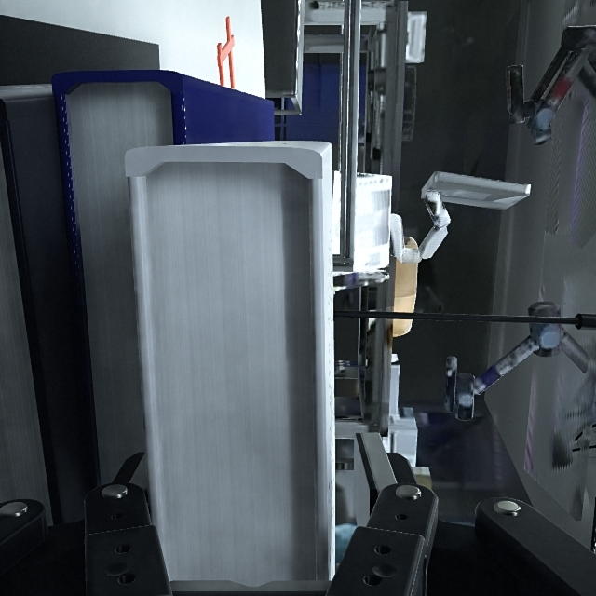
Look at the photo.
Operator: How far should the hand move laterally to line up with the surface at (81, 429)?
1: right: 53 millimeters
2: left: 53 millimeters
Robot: 2: left: 53 millimeters
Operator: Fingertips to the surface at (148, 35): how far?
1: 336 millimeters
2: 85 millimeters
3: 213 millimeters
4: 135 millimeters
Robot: 1: 336 millimeters
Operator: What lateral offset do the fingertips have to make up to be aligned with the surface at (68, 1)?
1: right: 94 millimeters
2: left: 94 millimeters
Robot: 2: left: 94 millimeters
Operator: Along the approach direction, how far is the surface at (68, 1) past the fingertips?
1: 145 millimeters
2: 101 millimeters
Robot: 1: 145 millimeters
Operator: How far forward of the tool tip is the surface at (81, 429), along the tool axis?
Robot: 8 millimeters.
